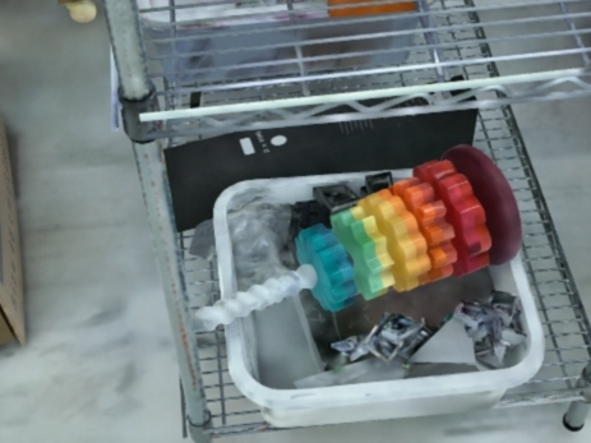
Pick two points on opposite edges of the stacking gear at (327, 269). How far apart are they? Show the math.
Real span ≈ 10.0 cm
Edge pixels: (310, 227), (343, 308)
Span in the image = √((343 − 310)² + (308 − 227)²) = 87 px
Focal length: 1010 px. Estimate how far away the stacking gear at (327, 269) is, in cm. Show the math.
Distance from the camera = focal length × real span ÷ span in the image = 1010 × 10.0 ÷ 87 = 116.1 cm
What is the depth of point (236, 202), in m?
1.319
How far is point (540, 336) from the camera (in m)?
1.155
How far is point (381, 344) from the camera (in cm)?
117.6
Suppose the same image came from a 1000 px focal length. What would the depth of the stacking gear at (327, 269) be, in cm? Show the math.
Distance from the camera = focal length × real span ÷ span in the image = 1000 × 10.0 ÷ 87 = 114.9 cm
